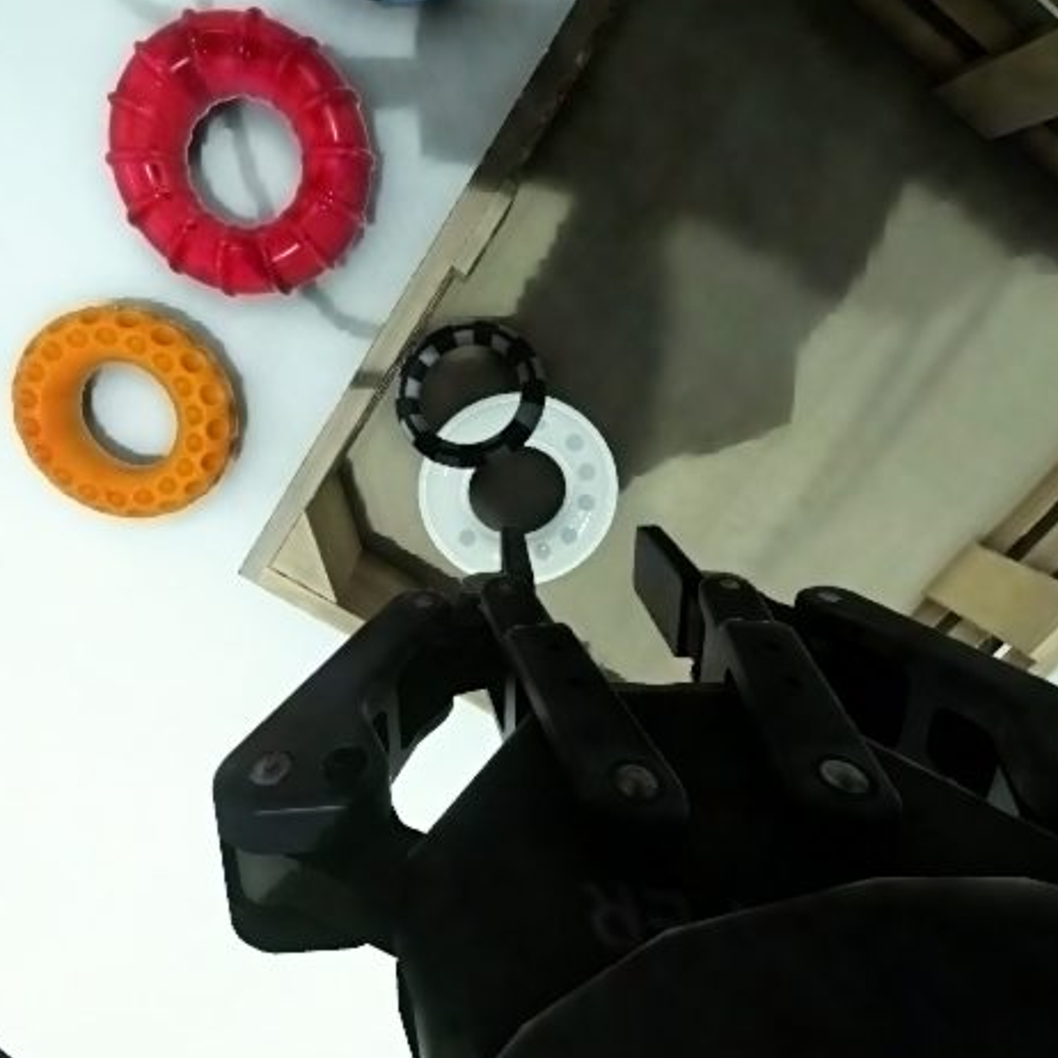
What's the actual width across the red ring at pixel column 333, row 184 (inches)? 3.5 in or so.
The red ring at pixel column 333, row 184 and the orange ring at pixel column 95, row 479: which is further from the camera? It would be the orange ring.
